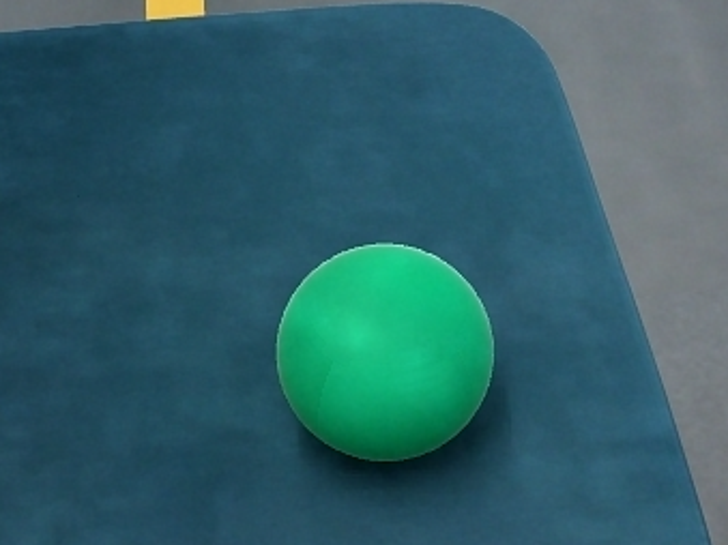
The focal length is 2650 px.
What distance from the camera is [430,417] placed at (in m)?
0.76

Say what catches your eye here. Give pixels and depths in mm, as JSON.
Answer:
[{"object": "green ball", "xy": [389, 380], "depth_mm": 747}]

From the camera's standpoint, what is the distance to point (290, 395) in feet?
2.52

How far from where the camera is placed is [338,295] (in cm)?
75.5

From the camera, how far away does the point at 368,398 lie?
74.9 centimetres

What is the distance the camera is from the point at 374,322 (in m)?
0.75

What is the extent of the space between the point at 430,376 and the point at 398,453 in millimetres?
29

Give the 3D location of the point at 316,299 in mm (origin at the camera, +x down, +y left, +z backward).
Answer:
(8, 14, -759)

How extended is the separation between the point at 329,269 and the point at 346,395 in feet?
0.13

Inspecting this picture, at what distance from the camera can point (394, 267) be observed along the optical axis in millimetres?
759

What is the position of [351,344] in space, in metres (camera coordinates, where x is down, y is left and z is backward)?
(0.020, 0.004, -0.748)

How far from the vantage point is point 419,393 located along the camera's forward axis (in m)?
0.75

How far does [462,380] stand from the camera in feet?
2.48

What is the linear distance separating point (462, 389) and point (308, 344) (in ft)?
0.15

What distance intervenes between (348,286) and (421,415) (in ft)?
0.14
